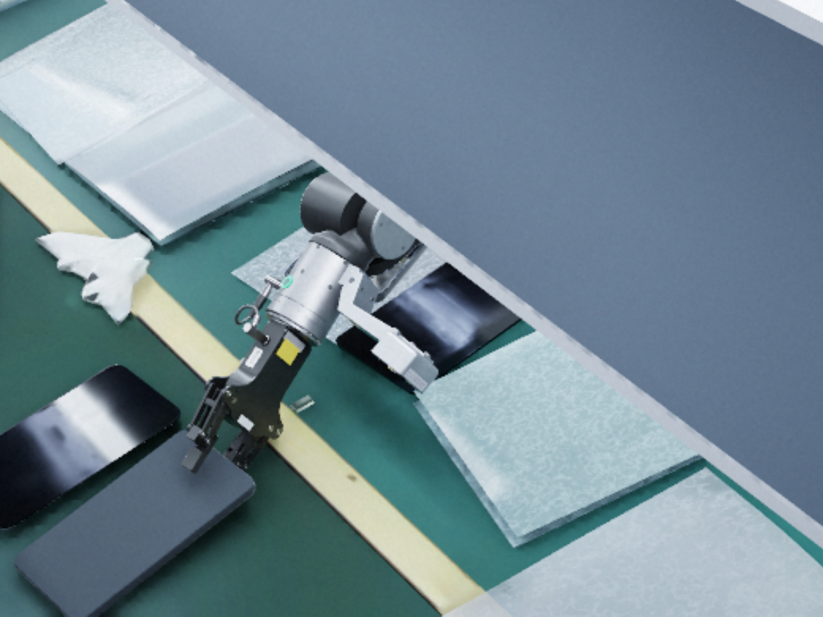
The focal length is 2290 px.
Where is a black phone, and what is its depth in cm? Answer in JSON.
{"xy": [18, 475], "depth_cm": 206.5}
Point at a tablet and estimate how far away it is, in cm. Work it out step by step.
Location: (144, 541)
Edge pixels: (44, 595), (223, 455)
Size in pixels = √((223 - 44)² + (595 - 455)²) = 227 px
Actual size ≈ 19.6 cm
Distance = focal length × actual size / size in pixels = 2290 × 19.6 / 227 = 197.7 cm
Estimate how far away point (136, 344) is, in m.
2.212
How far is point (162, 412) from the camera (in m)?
2.096
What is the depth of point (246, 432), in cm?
202.6
